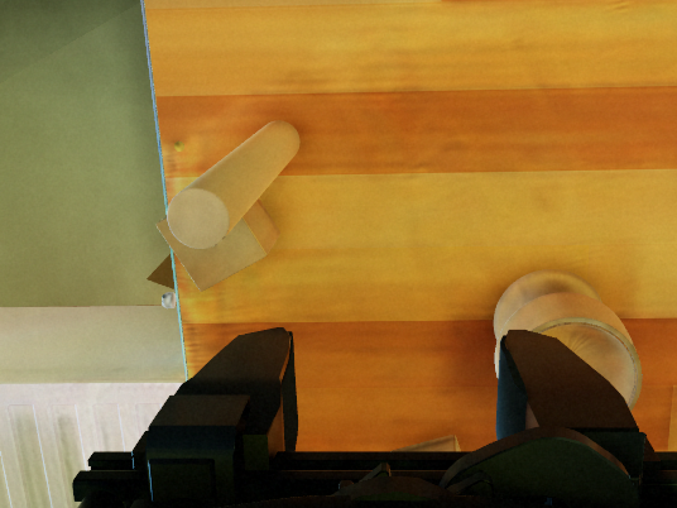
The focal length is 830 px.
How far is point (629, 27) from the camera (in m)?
0.294
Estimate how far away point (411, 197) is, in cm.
31.6
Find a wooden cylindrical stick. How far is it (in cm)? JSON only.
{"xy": [210, 211], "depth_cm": 19.9}
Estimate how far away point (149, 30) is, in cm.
29.9
